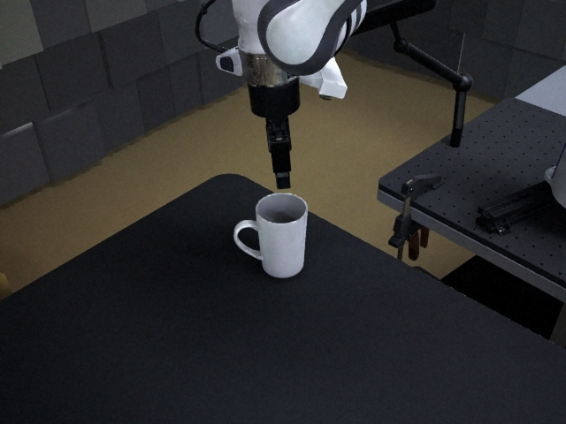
The camera sees pixel (395,227) at a depth of 111.9cm.
The camera sees the white mug near (290,224) at a depth of 96.3cm.
The camera sees pixel (263,273) at a depth of 105.3cm.
